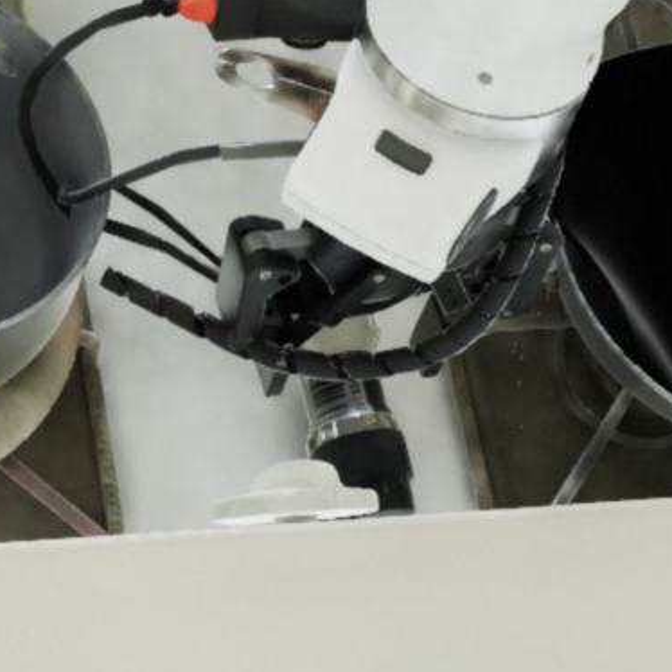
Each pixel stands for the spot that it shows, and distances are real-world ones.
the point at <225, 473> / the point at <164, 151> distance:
16.5 centimeters
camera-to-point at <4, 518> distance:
89.3 centimeters
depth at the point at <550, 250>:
87.2 centimeters
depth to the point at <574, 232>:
94.5 centimeters
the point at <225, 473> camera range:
92.6 centimeters
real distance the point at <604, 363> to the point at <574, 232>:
6.1 centimeters
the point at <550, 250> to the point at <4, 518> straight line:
25.8 centimeters
